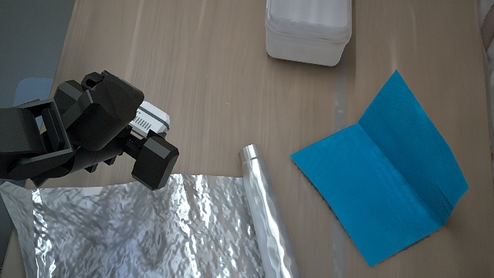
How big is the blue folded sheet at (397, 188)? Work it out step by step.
Real span ≈ 21.7 cm
Opposite edges: (352, 125), (430, 233)
Span in pixels = √((430 - 352)² + (233 - 125)²) = 133 px
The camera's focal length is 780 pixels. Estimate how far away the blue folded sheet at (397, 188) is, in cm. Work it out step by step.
Depth = focal length × real span / span in pixels = 780 × 21.7 / 133 = 127.3 cm
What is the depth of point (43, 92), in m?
1.798
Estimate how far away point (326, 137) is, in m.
1.270
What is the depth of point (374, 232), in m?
1.186
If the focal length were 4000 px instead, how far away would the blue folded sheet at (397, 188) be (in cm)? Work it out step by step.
Depth = focal length × real span / span in pixels = 4000 × 21.7 / 133 = 652.6 cm
